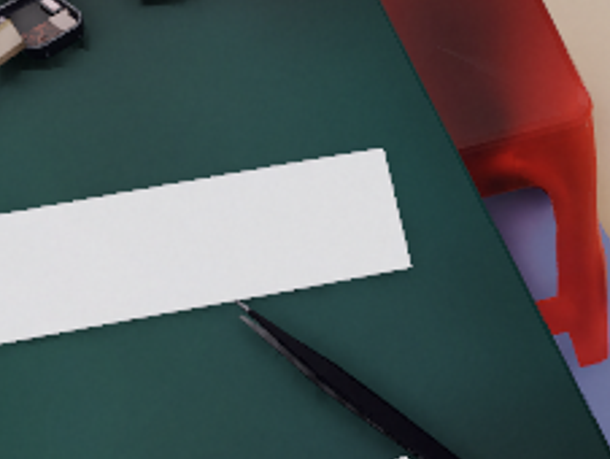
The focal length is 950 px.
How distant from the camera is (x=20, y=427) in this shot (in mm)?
399

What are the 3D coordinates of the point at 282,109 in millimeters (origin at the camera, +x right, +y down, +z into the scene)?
(-10, -60, 498)

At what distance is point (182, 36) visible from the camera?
21.36 inches

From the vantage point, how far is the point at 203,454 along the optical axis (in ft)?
1.245

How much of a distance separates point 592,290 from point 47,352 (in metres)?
0.837

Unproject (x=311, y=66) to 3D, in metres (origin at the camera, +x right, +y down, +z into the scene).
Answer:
(0.005, -0.085, 0.516)

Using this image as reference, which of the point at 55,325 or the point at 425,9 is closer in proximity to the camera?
the point at 55,325

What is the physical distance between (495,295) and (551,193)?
1.993 ft

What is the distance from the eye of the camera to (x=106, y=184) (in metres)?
0.479

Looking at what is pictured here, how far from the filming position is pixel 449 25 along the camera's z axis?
3.339 ft

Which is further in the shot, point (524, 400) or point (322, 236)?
point (322, 236)

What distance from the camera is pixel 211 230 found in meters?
0.451

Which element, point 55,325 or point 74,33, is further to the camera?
point 74,33

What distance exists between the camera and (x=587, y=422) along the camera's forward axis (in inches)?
14.37

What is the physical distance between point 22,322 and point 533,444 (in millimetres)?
225

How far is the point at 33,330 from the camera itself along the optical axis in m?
0.427

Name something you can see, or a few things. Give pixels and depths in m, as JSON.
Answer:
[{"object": "white paper sheet", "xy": [39, 276], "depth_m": 0.446}]

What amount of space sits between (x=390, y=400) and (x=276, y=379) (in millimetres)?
49
